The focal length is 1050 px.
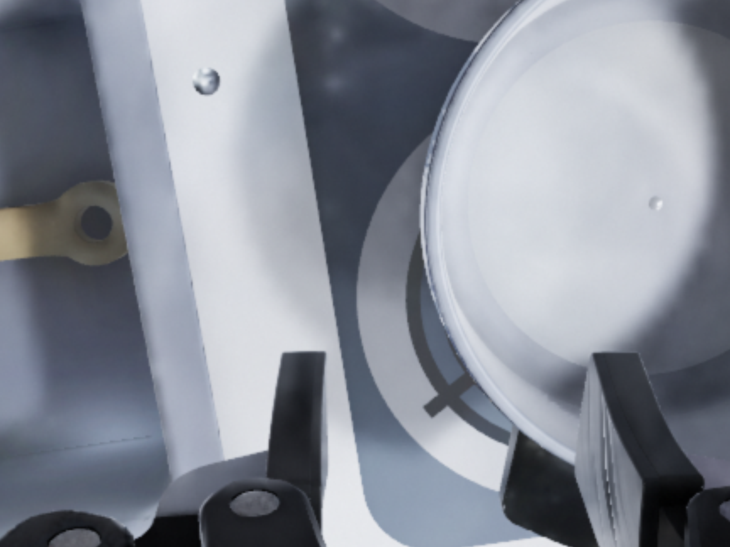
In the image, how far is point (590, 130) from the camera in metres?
0.28

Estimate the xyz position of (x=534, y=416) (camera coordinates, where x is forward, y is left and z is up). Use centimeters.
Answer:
(23.6, -3.9, -3.2)

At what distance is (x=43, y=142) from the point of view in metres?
0.35

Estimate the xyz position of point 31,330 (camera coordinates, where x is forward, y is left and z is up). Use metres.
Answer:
(0.356, 0.114, -0.019)

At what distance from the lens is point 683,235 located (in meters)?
0.28

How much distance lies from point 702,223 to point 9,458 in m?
0.24

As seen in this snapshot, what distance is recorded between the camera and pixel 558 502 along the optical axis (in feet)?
0.77

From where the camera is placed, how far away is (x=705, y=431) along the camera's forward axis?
0.26 m

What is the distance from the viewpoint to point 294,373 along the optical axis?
0.476 ft

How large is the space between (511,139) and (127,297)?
0.487ft

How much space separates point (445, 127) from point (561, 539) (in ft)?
0.32

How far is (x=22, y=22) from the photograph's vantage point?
340 millimetres

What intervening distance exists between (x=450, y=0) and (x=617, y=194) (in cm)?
6.8

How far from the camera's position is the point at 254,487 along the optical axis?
0.12 metres

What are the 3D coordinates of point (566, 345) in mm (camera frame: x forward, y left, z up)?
(285, -55, -20)

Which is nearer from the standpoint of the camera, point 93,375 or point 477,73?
point 477,73

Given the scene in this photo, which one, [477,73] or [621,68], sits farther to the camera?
[621,68]

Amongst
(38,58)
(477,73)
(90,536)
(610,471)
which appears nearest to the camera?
(90,536)

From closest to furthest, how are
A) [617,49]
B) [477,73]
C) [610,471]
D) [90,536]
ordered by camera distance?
[90,536], [610,471], [477,73], [617,49]

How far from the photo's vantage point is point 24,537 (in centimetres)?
10.7

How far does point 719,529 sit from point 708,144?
188mm
